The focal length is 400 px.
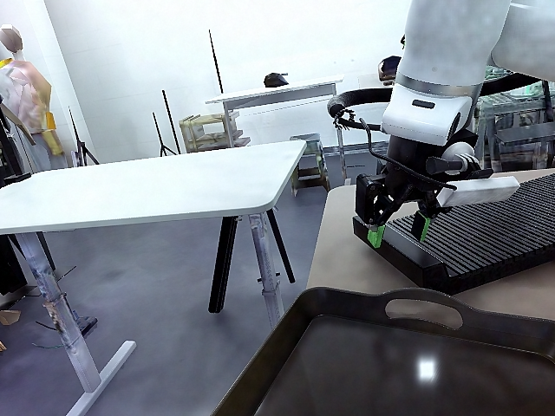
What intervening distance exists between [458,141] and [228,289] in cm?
195.9

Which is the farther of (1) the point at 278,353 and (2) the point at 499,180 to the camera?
(1) the point at 278,353

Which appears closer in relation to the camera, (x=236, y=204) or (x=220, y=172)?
(x=236, y=204)

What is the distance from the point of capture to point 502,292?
47.8 centimetres

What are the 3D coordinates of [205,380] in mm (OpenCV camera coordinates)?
(-297, 705, 1634)

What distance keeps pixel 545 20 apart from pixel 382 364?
357 mm

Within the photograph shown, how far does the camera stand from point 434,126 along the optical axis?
369mm

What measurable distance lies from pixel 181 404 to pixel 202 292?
768mm

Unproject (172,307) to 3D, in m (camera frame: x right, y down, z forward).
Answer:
(-0.572, 0.539, 2.164)

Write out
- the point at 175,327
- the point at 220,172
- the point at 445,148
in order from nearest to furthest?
the point at 445,148
the point at 220,172
the point at 175,327

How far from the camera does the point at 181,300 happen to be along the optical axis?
7.256ft

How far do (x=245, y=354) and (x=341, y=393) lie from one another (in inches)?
57.00

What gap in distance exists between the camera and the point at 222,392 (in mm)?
1560

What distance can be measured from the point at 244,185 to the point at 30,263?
898mm

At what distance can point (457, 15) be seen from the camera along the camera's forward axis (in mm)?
354

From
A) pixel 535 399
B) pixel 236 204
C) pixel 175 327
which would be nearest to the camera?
pixel 535 399

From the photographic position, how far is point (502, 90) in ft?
1.615

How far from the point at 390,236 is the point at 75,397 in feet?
5.504

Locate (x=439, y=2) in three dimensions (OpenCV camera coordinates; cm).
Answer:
(14.5, -18.5, 35.7)

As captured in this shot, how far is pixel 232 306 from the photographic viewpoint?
2.079m

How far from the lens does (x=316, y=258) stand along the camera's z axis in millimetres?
623

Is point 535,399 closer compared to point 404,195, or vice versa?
point 535,399

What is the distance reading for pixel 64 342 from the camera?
5.011 ft
